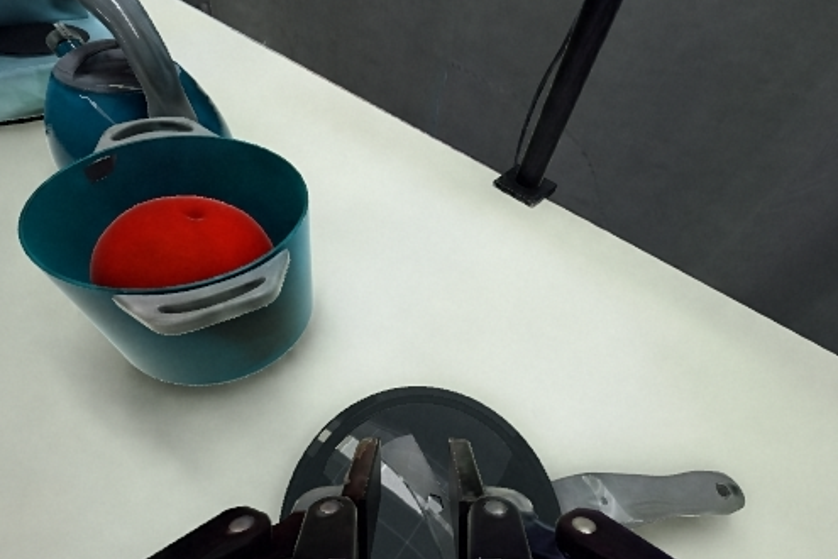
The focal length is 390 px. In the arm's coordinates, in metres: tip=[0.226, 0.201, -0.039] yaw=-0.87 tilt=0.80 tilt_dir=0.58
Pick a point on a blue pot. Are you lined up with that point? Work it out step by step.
Blue pot: pixel (226, 310)
Spot straight below the gripper: (409, 478)
Offset right in the picture ≈ -0.070 m
Offset up in the picture ≈ 0.044 m
Picture right, in the arm's axes = (cos(yaw), sin(yaw)) = (cos(-0.87), sin(-0.87)) = (0.645, -0.764)
Picture up, in the arm's axes = (-sin(yaw), cos(yaw)) = (0.764, 0.645)
Move = offset right * picture right + offset up * picture up = -0.070 * (0.645, -0.764) + 0.044 * (0.764, 0.645) = (-0.012, 0.082) m
New position = tip + move = (0.226, 0.201) + (-0.012, 0.082) = (0.214, 0.283) m
Distance to move = sqrt((-0.012)^2 + 0.082^2) = 0.083 m
Lined up (within 0.02 m)? 0.083 >= 0.02, so no
